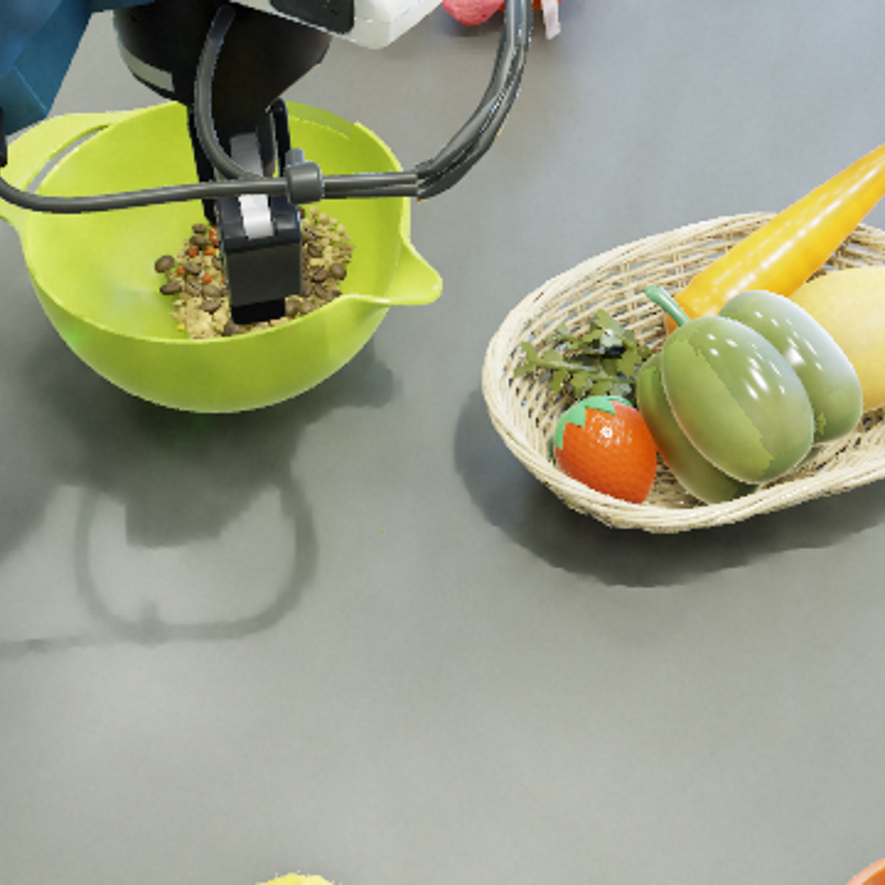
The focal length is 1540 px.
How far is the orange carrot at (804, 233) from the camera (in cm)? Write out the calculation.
Real span ≈ 3.0 cm
Edge pixels: (786, 208), (825, 261)
Span in pixels = √((825 − 786)² + (261 − 208)²) = 66 px
Depth = focal length × real span ÷ span in pixels = 1540 × 3.0 ÷ 66 = 70.0 cm
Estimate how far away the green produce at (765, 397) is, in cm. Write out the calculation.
Real span ≈ 9.3 cm
Edge pixels: (637, 392), (862, 402)
Span in pixels = √((862 − 637)² + (402 − 392)²) = 225 px
Depth = focal length × real span ÷ span in pixels = 1540 × 9.3 ÷ 225 = 63.7 cm
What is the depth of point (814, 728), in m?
0.620
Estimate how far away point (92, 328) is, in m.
0.688
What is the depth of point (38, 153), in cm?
78.7
